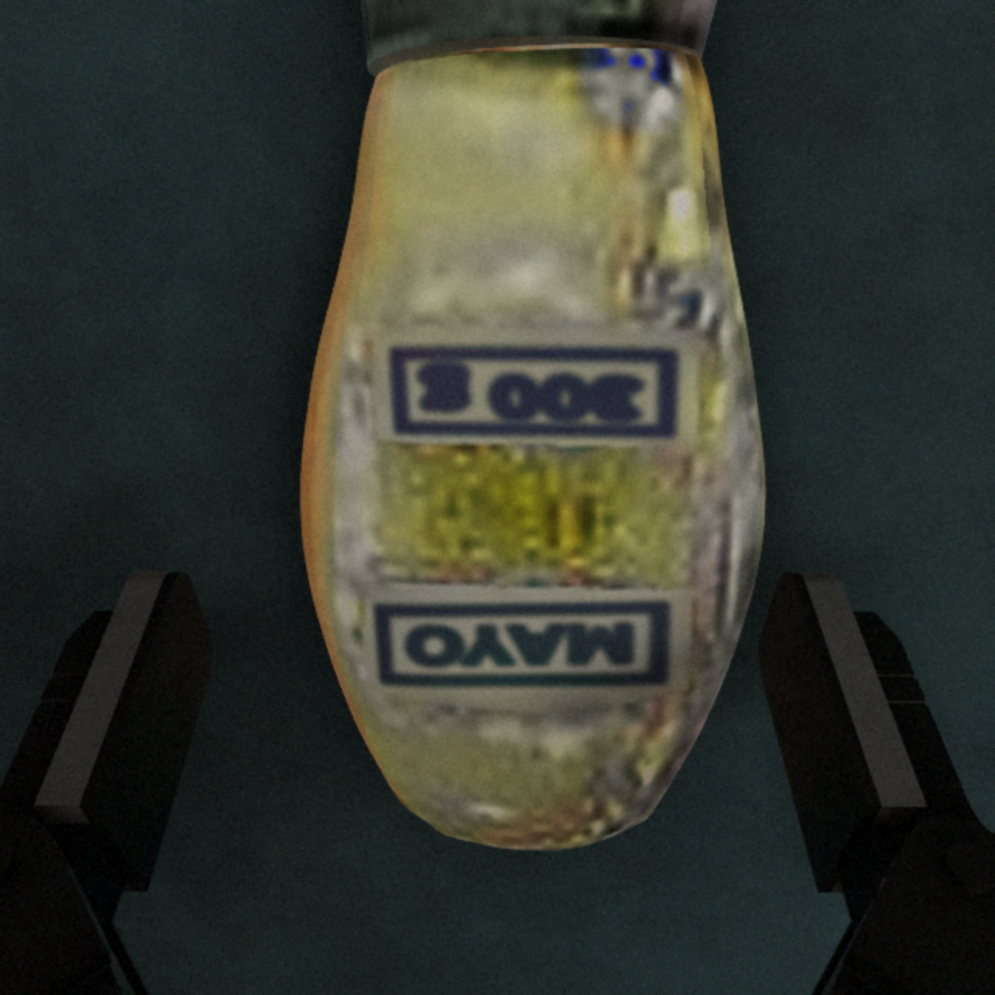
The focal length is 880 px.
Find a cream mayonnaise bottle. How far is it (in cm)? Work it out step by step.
Pixel: (574, 479)
Endpoints: (304, 425), (760, 425)
Apparent size = 760 - 304 = 456 px
Actual size ≈ 6.7 cm
Depth = focal length × actual size / apparent size = 880 × 6.7 / 456 = 12.9 cm
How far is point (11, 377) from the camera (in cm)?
16.3
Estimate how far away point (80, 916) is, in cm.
8.7
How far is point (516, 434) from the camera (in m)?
0.12
